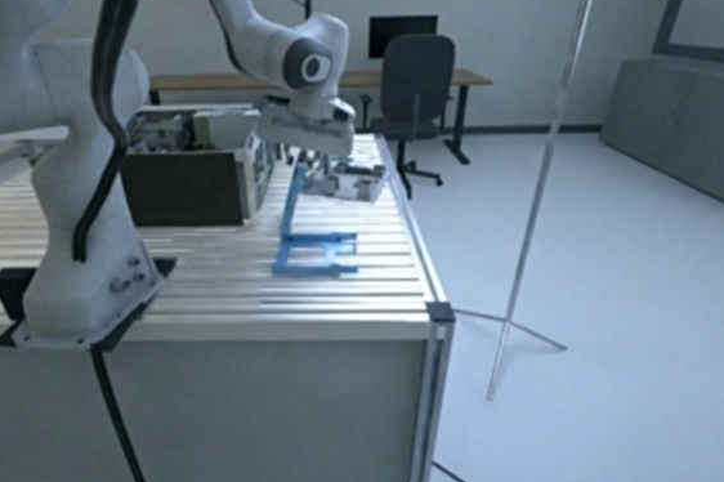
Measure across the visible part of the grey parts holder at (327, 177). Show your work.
Physical span ≈ 20.1 cm
Edges: (310, 173), (383, 187)
Span in pixels = √((383 − 310)² + (187 − 173)²) = 74 px
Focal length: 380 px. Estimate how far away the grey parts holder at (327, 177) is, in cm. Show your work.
Distance from the camera = focal length × physical span ÷ span in pixels = 380 × 20.1 ÷ 74 = 103.2 cm
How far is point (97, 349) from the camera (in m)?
0.53
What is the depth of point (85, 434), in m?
0.75
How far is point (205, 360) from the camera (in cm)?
65.6
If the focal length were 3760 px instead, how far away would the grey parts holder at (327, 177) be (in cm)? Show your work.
Distance from the camera = focal length × physical span ÷ span in pixels = 3760 × 20.1 ÷ 74 = 1021.3 cm
